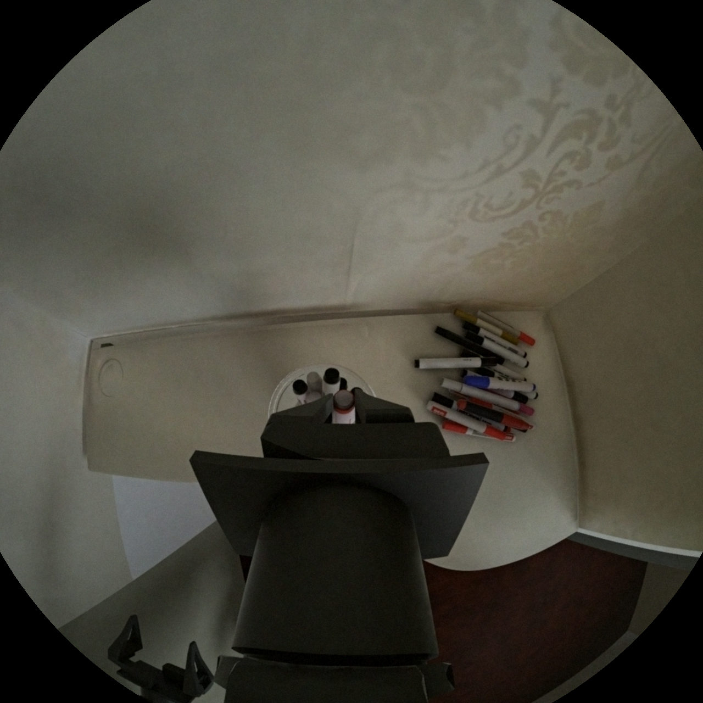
The depth of the black capped white marker at (469, 363) is 409 mm.
The point at (235, 611) is at a depth of 752 mm.
The depth of the point at (249, 394) is 393 mm.
Of the point at (352, 347) and the point at (298, 407), the one sitting further away is the point at (352, 347).
The point at (169, 407) lies at roughly 374 mm from the camera.
